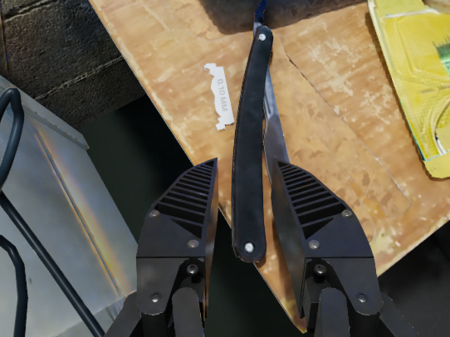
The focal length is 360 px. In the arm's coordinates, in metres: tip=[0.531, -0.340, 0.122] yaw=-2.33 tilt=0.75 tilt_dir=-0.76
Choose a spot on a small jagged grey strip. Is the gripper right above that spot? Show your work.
Small jagged grey strip: pixel (224, 114)
Where the gripper would land: (242, 187)
Gap right in the image ≈ -0.010 m
Gap up in the image ≈ 0.047 m
Image right, in the arm's axes = (cos(yaw), sin(yaw)) = (cos(-2.33), sin(-2.33)) = (-0.688, -0.725)
Image up, in the arm's axes = (-sin(yaw), cos(yaw)) = (0.725, -0.688)
Move = gap right * image right + gap up * image up = -0.010 * (-0.688, -0.725) + 0.047 * (0.725, -0.688) = (0.041, -0.025) m
New position = tip + move = (0.531, -0.340) + (0.041, -0.025) = (0.572, -0.365) m
Length of the move = sqrt(0.041^2 + (-0.025)^2) = 0.048 m
Lined up (within 0.02 m)? 0.048 >= 0.02, so no
